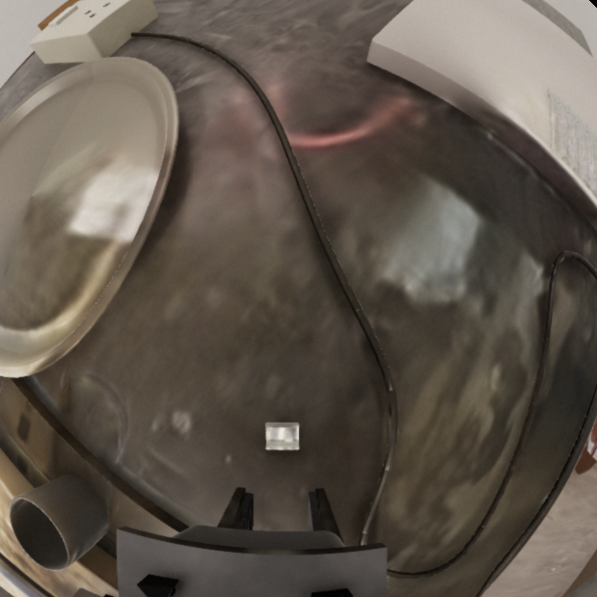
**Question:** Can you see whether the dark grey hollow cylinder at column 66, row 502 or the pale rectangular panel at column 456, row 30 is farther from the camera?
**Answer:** The pale rectangular panel.

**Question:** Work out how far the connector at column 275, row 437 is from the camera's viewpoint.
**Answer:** Approximately 129mm.

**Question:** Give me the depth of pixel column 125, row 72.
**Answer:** Approximately 150mm.

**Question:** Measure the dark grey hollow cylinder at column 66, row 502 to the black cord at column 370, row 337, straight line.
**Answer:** Approximately 183mm.

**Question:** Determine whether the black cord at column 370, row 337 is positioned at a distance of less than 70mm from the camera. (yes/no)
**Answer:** No.

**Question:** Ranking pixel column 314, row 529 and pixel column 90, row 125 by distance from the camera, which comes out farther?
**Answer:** Pixel column 90, row 125.

